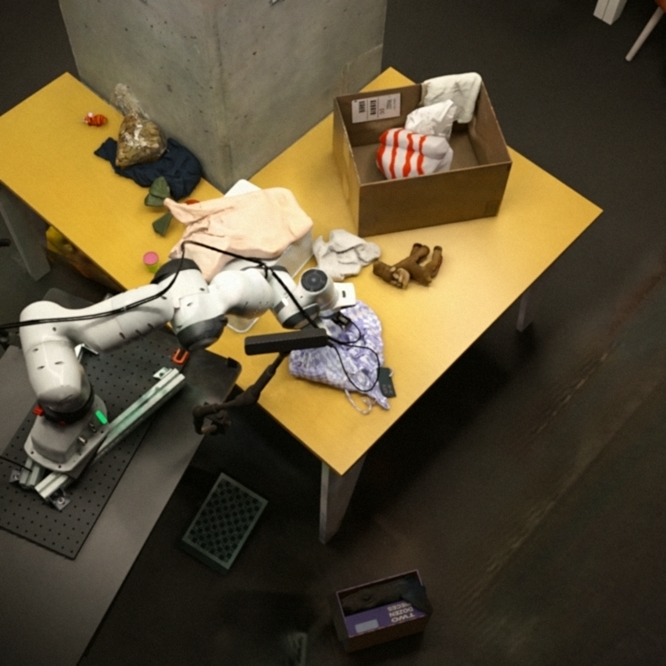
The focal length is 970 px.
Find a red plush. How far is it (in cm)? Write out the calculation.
Pixel: (161, 190)
Edge pixels: (144, 203), (169, 189)
Apparent size = √((169 − 144)² + (203 − 189)²) = 29 px
Physical size ≈ 9.3 cm
Depth = focal length × physical size ÷ apparent size = 970 × 9.3 ÷ 29 = 311.1 cm
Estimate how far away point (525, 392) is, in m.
3.633
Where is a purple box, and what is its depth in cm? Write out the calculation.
Pixel: (389, 597)
Edge pixels: (334, 624), (428, 597)
Apparent size = √((428 − 334)² + (624 − 597)²) = 98 px
Physical size ≈ 29.9 cm
Depth = focal length × physical size ÷ apparent size = 970 × 29.9 ÷ 98 = 295.9 cm
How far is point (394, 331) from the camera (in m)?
2.878
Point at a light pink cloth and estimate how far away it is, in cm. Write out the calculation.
Pixel: (270, 219)
Edge pixels: (186, 229), (311, 219)
Apparent size = √((311 − 186)² + (229 − 219)²) = 125 px
Physical size ≈ 36.0 cm
Depth = focal length × physical size ÷ apparent size = 970 × 36.0 ÷ 125 = 279.4 cm
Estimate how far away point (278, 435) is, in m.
3.512
